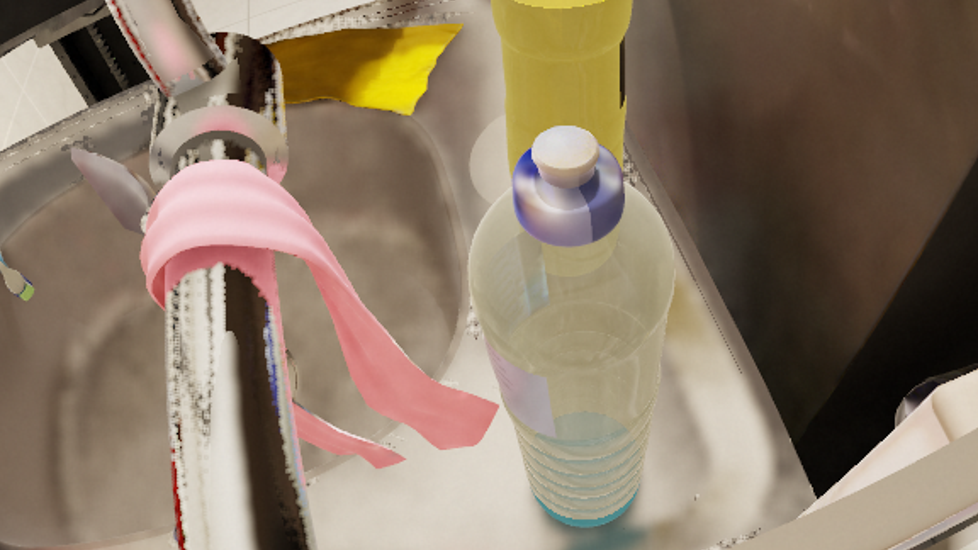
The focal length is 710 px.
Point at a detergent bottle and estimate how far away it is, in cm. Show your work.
Pixel: (554, 384)
Endpoints: (489, 360), (661, 352)
Span in the image = √((661 - 489)² + (360 - 352)²) = 172 px
Real span ≈ 5.3 cm
Distance = focal length · real span / span in the image = 710 · 5.3 / 172 = 21.9 cm
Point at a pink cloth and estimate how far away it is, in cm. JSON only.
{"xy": [445, 418], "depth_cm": 21.4}
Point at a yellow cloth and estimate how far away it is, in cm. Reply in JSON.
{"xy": [338, 68], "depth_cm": 52.1}
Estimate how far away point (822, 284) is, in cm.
44.7
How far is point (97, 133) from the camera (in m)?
0.522
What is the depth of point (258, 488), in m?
0.095
